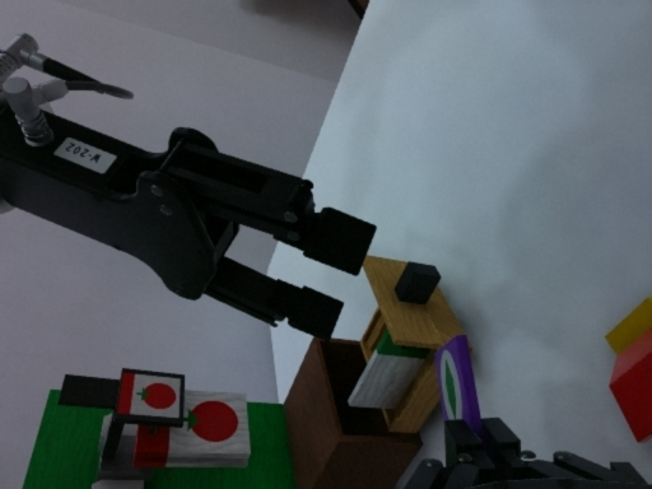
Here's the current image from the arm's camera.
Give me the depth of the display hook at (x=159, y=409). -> 31.4 centimetres
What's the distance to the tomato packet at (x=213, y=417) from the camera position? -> 34.8 centimetres
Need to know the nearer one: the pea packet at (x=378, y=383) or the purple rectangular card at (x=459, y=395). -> the purple rectangular card
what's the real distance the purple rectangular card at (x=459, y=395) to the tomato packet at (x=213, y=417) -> 21.0 centimetres
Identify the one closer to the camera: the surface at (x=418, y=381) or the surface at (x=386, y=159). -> the surface at (x=418, y=381)
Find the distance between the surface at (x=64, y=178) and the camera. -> 19.1 centimetres
